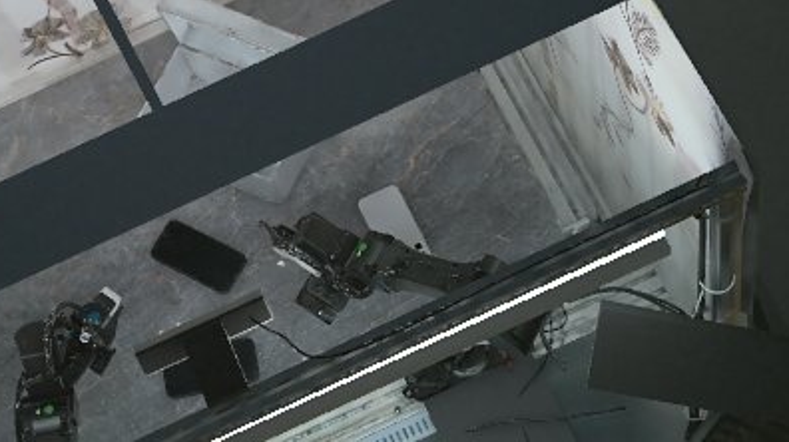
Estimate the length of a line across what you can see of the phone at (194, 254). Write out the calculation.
True size: about 14.9 cm
Edges: (159, 237), (238, 276)
Size in the image = sqrt((238 - 159)^2 + (276 - 237)^2) = 88 px
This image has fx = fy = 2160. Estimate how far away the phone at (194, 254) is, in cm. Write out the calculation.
Depth = focal length * true size / size in the image = 2160 * 14.9 / 88 = 365.7 cm
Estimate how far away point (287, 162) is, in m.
3.454
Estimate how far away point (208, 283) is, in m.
3.469
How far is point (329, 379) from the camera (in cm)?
239.7
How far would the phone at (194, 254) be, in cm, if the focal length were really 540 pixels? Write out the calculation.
Depth = focal length * true size / size in the image = 540 * 14.9 / 88 = 91.4 cm
